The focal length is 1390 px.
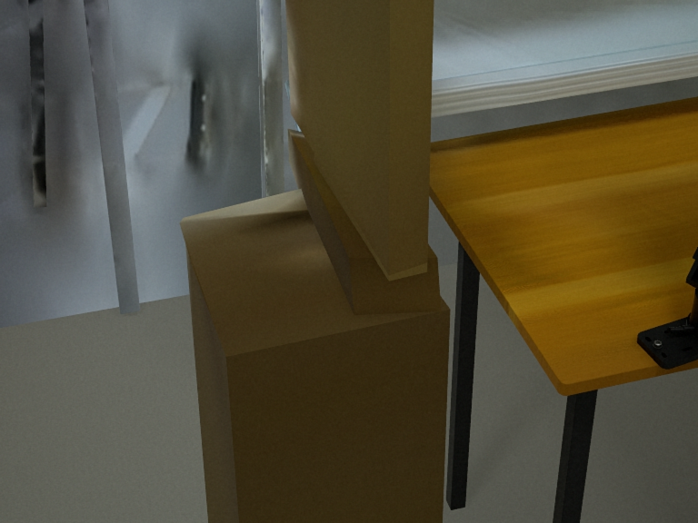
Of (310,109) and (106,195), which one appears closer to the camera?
(310,109)

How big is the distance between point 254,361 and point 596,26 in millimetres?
822

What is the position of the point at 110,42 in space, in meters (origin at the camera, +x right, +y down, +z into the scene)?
(-0.440, -0.405, 2.559)

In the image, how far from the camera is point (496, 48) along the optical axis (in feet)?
7.166

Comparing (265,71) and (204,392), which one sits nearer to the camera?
(204,392)

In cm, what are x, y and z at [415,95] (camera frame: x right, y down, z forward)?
(8.1, -20.1, 168.2)

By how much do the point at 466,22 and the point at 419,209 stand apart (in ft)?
1.832

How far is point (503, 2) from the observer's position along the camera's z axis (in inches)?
89.72

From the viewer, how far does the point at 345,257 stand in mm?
1898

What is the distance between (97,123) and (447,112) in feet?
2.833

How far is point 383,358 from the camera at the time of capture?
1924 mm

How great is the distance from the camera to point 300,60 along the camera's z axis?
201.4 centimetres

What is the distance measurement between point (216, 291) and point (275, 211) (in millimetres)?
209

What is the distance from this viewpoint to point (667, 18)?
2256 mm

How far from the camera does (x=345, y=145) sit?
6.203 feet

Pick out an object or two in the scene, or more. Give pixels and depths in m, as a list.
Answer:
- carton [332, 376]: 1.916 m

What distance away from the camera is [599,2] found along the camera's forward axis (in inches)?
89.97

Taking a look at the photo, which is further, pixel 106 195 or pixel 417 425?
pixel 106 195
